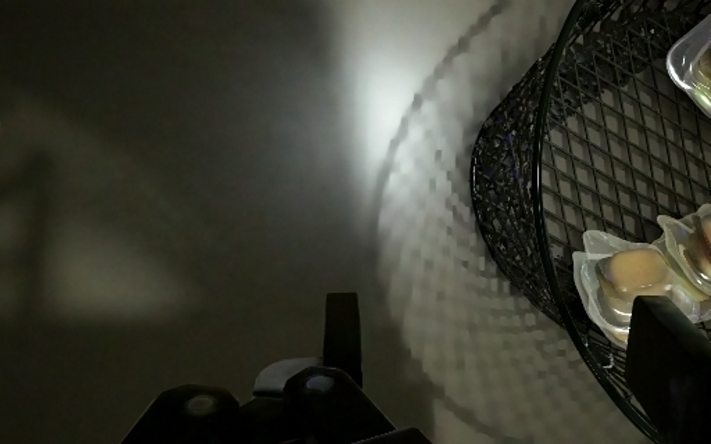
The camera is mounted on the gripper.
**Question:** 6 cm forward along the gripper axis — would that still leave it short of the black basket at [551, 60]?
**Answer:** No.

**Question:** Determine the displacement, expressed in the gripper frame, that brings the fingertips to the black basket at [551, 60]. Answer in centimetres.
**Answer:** 2.1 cm right, 5.7 cm up, 4.1 cm forward.

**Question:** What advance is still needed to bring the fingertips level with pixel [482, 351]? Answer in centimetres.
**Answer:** About 11.6 cm.

